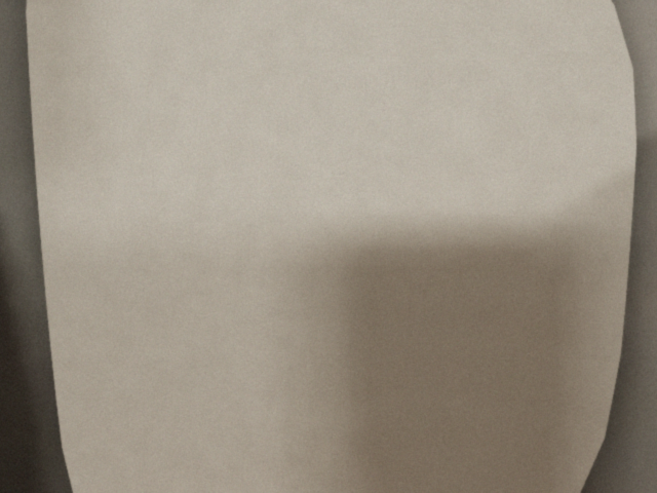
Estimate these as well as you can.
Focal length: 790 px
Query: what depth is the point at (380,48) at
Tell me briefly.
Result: Maybe 7.1 cm.
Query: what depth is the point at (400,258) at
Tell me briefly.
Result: Maybe 7.4 cm.
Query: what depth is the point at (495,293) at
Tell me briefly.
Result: Maybe 7.5 cm.
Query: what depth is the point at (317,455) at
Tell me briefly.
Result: Maybe 8.0 cm.
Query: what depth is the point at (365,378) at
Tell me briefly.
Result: Maybe 7.7 cm.
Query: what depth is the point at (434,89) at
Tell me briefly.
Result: Maybe 7.2 cm.
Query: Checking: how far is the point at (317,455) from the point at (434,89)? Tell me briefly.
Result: Best guess: 3.8 cm.
